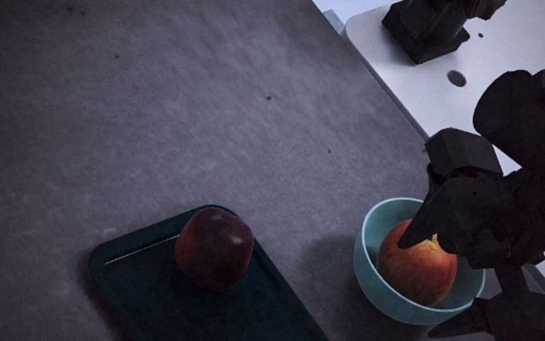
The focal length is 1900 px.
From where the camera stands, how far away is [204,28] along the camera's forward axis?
5.852ft

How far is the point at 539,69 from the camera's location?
194.9cm

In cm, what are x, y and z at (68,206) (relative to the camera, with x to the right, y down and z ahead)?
(-17.0, 3.0, 158.3)

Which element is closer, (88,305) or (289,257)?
(88,305)

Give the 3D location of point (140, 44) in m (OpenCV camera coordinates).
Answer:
(-0.121, -0.115, 1.735)

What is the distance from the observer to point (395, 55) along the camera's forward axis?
6.133 feet

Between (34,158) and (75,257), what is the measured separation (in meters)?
0.102

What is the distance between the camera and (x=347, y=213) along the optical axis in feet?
5.617

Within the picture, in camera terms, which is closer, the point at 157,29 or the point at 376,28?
the point at 157,29

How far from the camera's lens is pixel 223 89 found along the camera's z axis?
1744mm

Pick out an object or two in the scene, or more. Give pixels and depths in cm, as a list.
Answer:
- dark plum (226, 239): 154.1 cm

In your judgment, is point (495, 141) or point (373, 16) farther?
point (373, 16)

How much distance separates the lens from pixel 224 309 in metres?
1.575

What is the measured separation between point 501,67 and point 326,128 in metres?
0.249

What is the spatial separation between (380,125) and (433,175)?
0.323m

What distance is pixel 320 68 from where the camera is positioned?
1816mm

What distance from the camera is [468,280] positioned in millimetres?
1664
